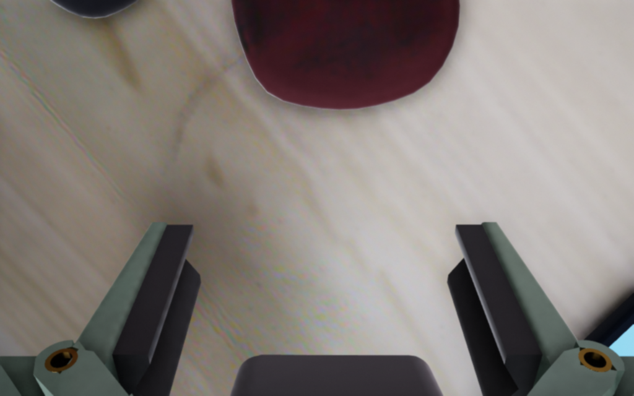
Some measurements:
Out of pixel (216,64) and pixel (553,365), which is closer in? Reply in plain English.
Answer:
That's pixel (553,365).
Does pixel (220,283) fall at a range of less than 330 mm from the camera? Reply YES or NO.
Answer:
YES
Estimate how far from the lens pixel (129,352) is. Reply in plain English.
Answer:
About 116 mm from the camera.
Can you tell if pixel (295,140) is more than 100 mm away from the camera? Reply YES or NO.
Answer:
YES
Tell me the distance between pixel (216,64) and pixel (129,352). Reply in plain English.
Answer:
I'd say 120 mm.
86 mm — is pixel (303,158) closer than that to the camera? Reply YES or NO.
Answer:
NO
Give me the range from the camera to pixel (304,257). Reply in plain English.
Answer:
I'd say 205 mm.
